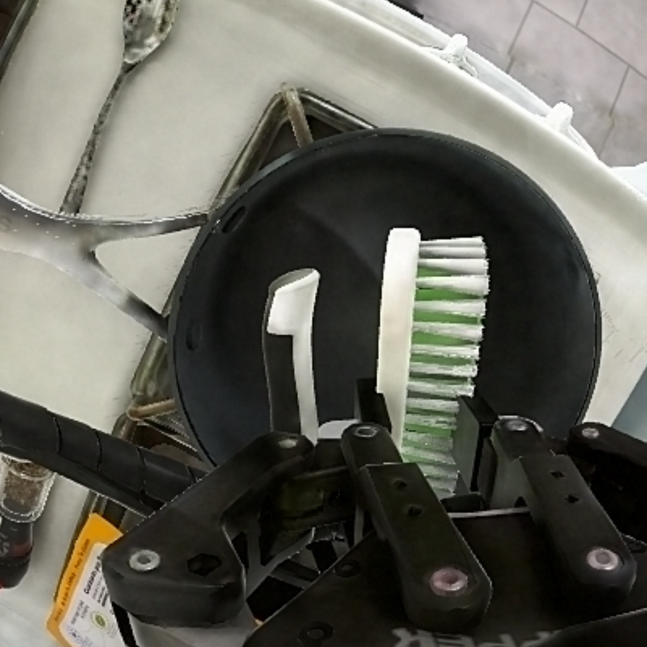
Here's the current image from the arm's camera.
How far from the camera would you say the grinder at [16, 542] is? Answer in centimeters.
30.7 centimeters.
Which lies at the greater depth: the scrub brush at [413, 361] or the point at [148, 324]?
The point at [148, 324].
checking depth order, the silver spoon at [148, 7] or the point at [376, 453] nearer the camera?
The point at [376, 453].
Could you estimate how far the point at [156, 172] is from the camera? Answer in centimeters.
28.4 centimeters.
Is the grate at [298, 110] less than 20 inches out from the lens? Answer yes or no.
Yes.
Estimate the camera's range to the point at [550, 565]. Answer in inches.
3.1 inches.
